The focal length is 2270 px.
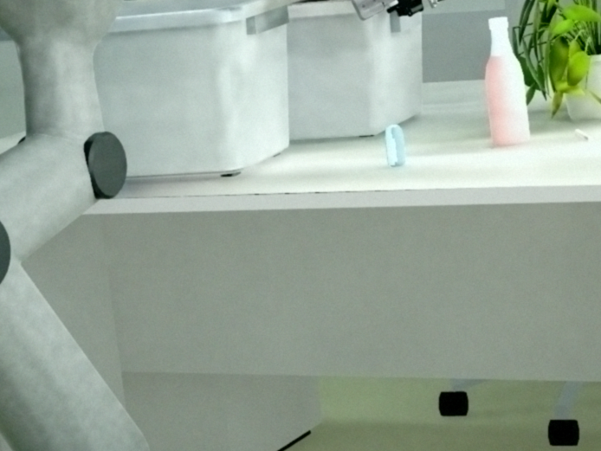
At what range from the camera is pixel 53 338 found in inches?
131.45

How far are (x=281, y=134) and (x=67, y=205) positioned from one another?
0.523 metres

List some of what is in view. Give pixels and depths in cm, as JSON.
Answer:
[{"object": "small light blue block", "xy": [392, 141], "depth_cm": 356.1}, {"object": "pink drink bottle", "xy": [506, 66], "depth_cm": 360.9}]

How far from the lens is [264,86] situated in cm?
372.1

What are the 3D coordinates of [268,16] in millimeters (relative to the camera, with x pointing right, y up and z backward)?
(-53, 339, -3679)

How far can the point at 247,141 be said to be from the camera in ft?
12.026

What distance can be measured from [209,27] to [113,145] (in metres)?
0.259

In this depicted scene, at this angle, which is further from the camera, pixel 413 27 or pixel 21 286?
pixel 413 27

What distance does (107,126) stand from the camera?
12.181 feet

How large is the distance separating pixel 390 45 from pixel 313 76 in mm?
145

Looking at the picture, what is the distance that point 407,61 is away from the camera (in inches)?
157.18

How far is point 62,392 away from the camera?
336.6 centimetres

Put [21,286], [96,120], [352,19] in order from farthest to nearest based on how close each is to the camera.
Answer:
[352,19] → [96,120] → [21,286]

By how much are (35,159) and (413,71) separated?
0.895m

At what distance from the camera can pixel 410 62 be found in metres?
4.009

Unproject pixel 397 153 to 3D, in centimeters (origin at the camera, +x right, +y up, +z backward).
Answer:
(15.1, 11.3, -356.4)

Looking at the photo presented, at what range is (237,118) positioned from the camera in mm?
3641

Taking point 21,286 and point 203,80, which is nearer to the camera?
point 21,286
